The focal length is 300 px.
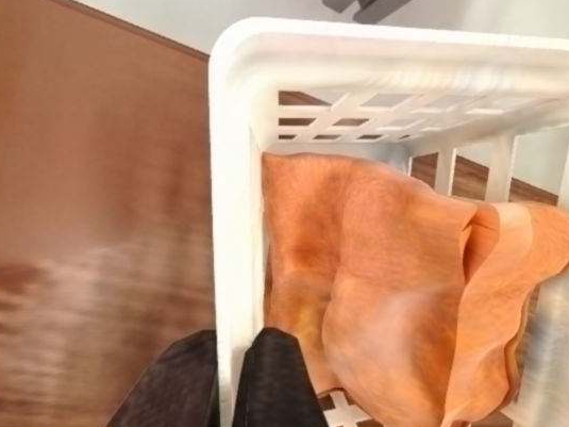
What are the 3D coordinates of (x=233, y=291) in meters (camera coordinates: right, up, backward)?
(-0.011, -0.016, -0.062)

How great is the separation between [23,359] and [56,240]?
0.157 feet

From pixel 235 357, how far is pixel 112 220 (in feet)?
0.24

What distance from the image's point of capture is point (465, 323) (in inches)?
3.24

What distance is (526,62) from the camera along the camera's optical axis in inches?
2.49

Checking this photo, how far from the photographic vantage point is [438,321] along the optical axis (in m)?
0.09

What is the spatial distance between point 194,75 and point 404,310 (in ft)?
0.34

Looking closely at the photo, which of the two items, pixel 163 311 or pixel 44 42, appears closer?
pixel 44 42

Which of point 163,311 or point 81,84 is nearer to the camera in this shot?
point 81,84

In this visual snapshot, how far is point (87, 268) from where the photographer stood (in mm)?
112

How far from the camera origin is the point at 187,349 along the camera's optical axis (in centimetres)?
6.1

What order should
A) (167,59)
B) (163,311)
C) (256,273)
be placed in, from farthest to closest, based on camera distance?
(163,311) > (167,59) > (256,273)

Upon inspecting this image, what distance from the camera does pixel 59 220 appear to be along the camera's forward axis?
0.346ft

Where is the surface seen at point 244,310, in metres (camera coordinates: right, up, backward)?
(-0.009, -0.020, -0.064)

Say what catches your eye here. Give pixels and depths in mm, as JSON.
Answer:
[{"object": "orange cloth", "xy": [435, 334], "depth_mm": 88}]

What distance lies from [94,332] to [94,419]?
0.127 ft

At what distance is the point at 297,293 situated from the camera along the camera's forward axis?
11.1cm

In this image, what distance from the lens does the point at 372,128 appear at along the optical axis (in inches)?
3.79
